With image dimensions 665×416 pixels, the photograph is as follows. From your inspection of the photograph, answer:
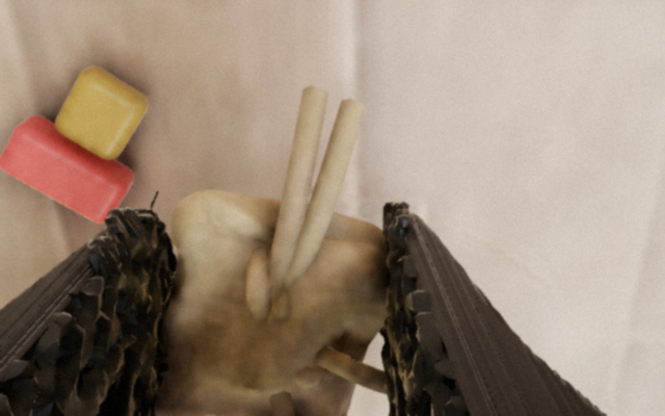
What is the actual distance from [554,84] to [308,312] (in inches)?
3.81

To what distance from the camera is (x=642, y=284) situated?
17.5cm

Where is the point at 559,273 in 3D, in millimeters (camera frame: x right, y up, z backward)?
(61, -17, -174)

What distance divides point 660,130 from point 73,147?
5.45 inches

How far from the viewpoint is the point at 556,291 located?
177 mm

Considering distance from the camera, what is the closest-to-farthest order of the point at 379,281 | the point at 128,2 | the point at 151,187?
the point at 379,281 < the point at 128,2 < the point at 151,187

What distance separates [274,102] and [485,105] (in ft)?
0.16

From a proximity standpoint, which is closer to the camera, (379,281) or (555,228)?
(379,281)

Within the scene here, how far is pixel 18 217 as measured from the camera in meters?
0.17

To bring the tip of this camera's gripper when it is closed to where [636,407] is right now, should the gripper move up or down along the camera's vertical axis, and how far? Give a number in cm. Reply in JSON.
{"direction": "down", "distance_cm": 5.5}

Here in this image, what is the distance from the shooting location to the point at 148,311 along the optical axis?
0.272 feet

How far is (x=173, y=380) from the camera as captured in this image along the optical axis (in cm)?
9.0

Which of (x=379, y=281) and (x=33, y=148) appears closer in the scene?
(x=379, y=281)

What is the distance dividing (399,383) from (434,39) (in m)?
0.09

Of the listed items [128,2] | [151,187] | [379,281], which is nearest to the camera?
[379,281]

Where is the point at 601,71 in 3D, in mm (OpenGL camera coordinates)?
(61, 31, -148)

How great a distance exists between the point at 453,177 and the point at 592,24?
4.6 cm

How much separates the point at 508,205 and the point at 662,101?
0.04 m

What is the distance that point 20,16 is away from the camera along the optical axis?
143 millimetres

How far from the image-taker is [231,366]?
8.5 centimetres

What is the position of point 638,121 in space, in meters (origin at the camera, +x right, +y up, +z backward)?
(0.073, 0.021, -0.154)

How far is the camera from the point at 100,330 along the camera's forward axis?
2.65 inches

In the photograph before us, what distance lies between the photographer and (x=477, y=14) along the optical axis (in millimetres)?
143

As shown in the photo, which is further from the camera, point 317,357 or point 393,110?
point 393,110

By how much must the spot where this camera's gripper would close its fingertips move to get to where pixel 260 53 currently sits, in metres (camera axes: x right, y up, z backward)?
(-0.008, 0.040, -0.056)

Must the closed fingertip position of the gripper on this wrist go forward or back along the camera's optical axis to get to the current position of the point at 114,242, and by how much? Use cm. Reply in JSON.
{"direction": "back", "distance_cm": 1.9}

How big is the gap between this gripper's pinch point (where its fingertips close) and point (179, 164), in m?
0.08
